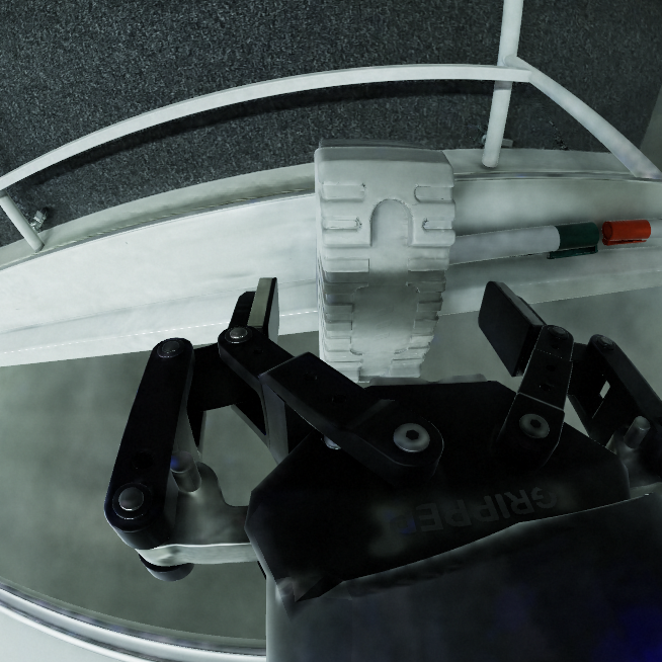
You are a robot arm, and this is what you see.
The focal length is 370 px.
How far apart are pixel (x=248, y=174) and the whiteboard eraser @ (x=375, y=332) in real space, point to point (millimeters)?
About 832 millimeters, straight-line.
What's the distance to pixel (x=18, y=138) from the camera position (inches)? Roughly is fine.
Approximately 25 inches.
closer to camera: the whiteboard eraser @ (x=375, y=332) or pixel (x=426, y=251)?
Pixel (x=426, y=251), it seems.
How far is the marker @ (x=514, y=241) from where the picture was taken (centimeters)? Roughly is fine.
I'd say 21 centimeters.
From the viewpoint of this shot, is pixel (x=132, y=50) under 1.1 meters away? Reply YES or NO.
YES
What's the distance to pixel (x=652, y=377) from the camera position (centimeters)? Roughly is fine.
Pixel (x=652, y=377) sits about 46 centimeters away.
